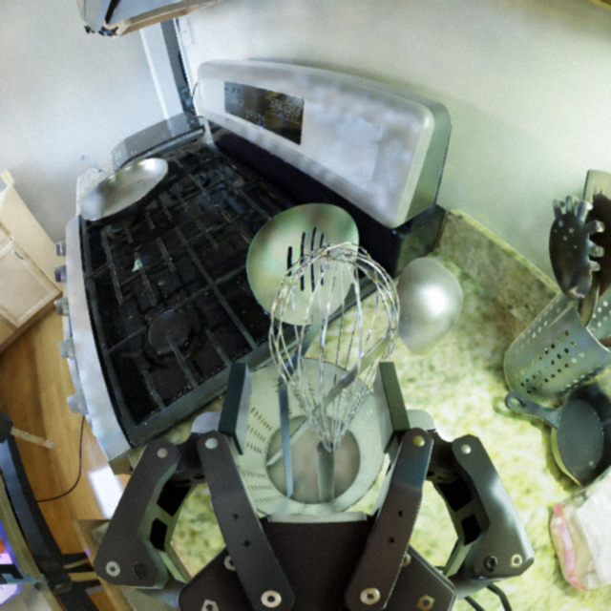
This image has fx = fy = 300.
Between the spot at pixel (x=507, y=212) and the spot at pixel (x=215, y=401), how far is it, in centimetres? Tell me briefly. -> Around 51.6 centimeters, point to point.
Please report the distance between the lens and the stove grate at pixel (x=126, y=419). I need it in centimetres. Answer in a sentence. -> I'd estimate 35.3 centimeters.
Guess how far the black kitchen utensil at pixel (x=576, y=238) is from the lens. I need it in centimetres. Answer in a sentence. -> The depth is 19.0 centimeters.
